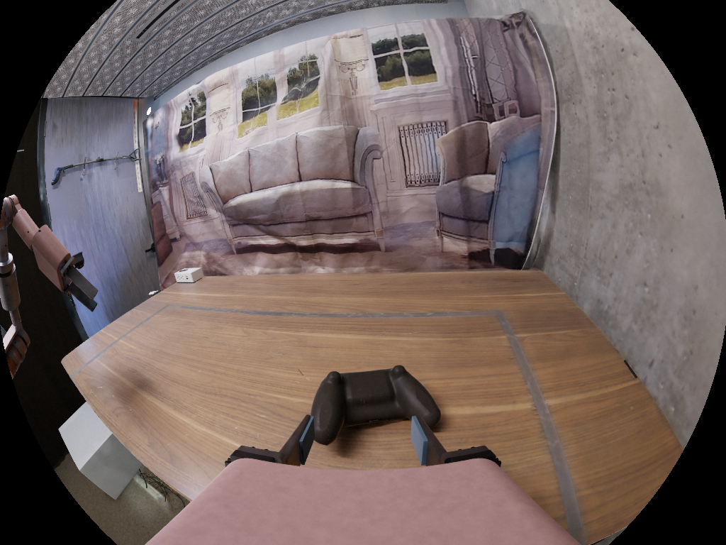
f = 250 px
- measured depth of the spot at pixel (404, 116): 0.63 m
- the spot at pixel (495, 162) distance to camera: 0.62 m
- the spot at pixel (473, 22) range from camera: 0.45 m
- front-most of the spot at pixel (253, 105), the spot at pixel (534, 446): The spot at pixel (534, 446)
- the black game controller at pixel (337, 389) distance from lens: 0.29 m
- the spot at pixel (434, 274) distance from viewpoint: 0.74 m
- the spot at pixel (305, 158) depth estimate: 0.65 m
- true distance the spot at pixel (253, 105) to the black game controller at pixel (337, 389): 0.91 m
